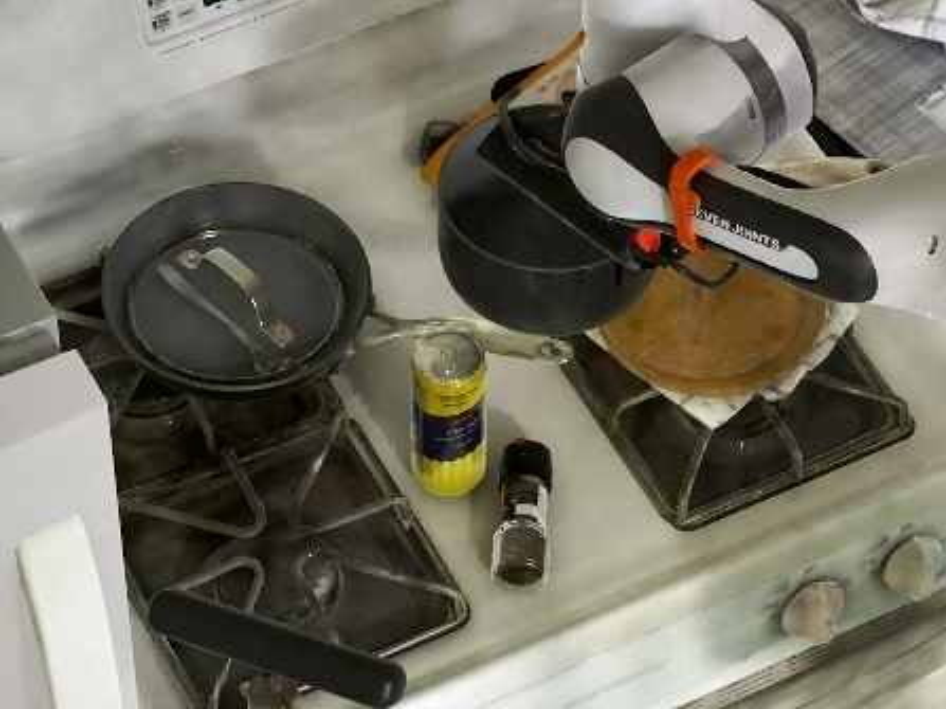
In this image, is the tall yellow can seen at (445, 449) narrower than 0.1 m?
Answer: Yep
